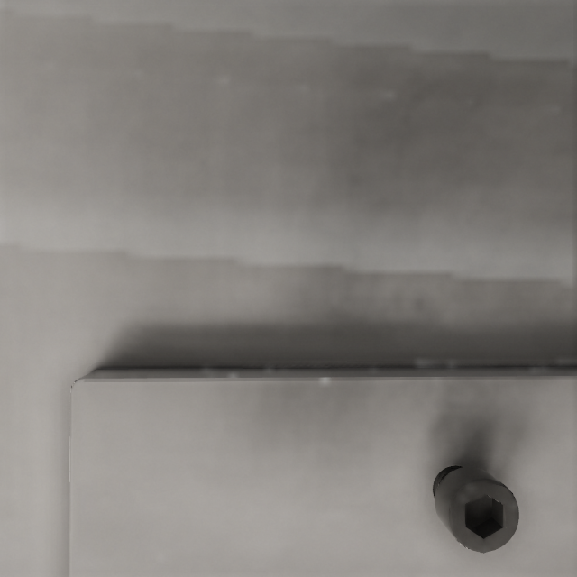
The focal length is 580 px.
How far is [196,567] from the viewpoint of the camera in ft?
0.37

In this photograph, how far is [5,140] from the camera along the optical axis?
12.5 cm

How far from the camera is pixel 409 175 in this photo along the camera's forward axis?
0.429ft

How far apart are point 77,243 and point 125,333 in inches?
0.86

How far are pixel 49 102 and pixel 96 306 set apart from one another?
4.5cm

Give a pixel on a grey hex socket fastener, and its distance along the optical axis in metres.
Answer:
[479,501], 0.106 metres

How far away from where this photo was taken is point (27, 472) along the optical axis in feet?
0.41

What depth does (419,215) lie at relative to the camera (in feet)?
0.43

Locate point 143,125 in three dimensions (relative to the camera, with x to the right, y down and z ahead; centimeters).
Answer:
(-3.2, -3.6, 12.7)

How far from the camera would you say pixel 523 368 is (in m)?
0.13

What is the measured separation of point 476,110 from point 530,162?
0.056 feet

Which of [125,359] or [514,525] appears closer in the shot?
[514,525]

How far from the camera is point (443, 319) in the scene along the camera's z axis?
0.13 meters

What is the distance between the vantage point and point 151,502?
0.370 feet

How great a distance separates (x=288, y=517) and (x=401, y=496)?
23mm

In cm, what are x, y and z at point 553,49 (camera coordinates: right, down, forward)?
(6.1, -5.5, 13.3)
